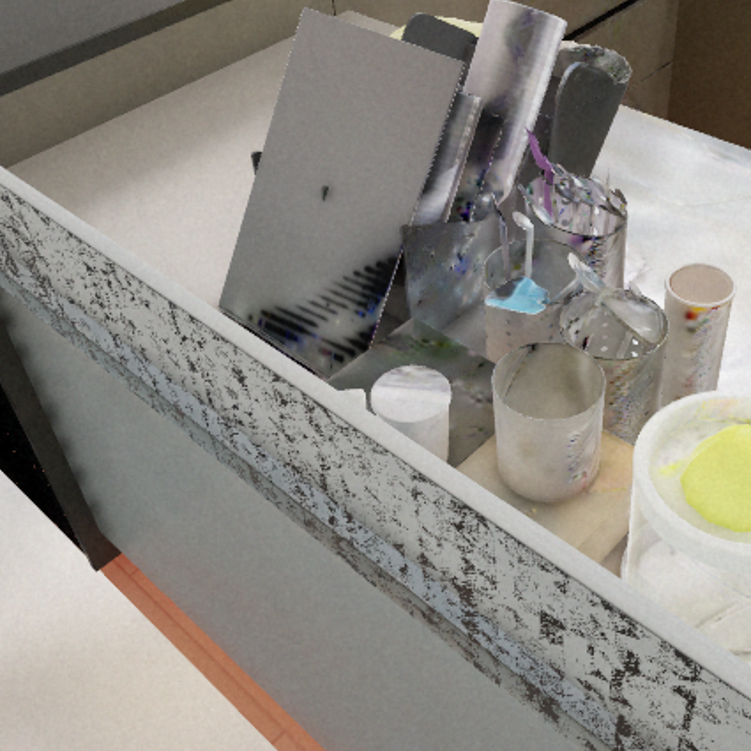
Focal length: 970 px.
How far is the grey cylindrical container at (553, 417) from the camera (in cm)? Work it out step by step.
Actual span ≈ 13.2 cm
Opposite edges: (548, 341), (548, 501)
Span in pixels = 501 - 341 = 160 px
Distance = focal length × actual span / span in pixels = 970 × 13.2 / 160 = 80.0 cm
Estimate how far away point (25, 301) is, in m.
1.219
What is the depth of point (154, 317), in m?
0.959
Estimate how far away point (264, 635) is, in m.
1.356
